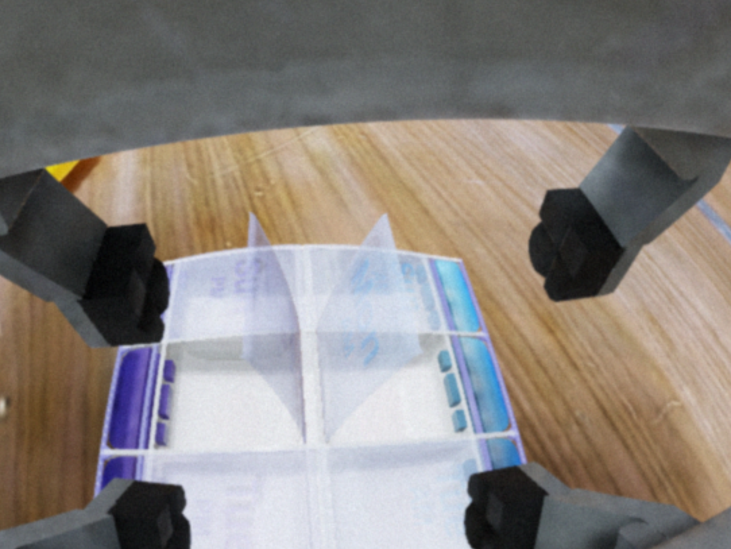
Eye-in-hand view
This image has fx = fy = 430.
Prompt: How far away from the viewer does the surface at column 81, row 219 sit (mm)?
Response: about 65 millimeters

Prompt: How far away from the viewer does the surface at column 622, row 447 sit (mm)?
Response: about 125 millimeters

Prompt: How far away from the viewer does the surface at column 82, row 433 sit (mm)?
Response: about 105 millimeters

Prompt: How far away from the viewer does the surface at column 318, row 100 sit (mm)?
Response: about 34 millimeters

